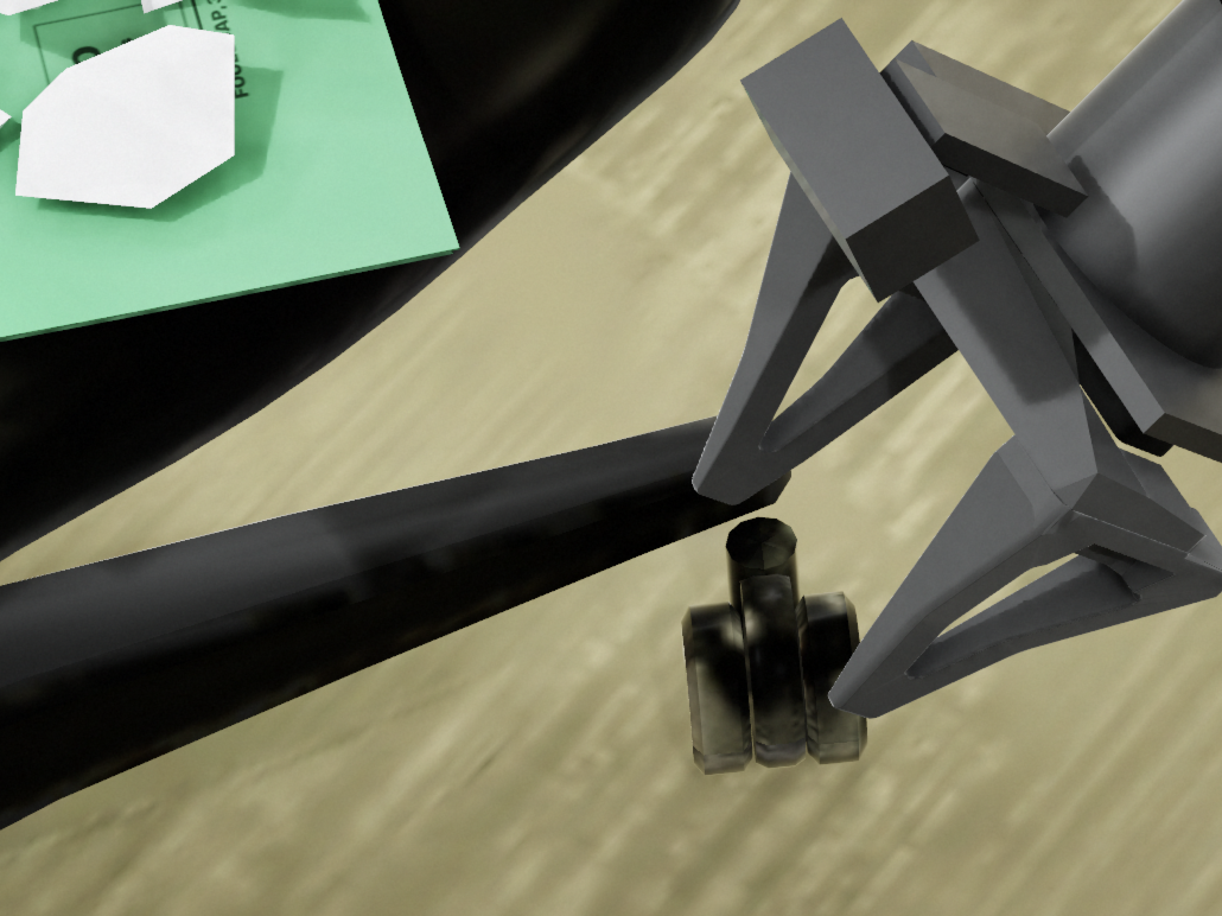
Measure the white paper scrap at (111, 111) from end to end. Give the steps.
True span ≈ 4.4 cm
Opposite edges: (29, 104), (233, 123)
Span in the image = √((233 − 29)² + (123 − 104)²) = 205 px
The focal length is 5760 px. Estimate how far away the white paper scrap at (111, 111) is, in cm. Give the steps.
Distance = focal length × true span / span in the image = 5760 × 4.4 / 205 = 123.6 cm
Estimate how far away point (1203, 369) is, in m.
1.113
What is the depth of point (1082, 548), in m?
1.102
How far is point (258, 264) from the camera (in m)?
1.207
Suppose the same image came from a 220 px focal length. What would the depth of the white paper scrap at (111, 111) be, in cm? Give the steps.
Distance = focal length × true span / span in the image = 220 × 4.4 / 205 = 4.7 cm
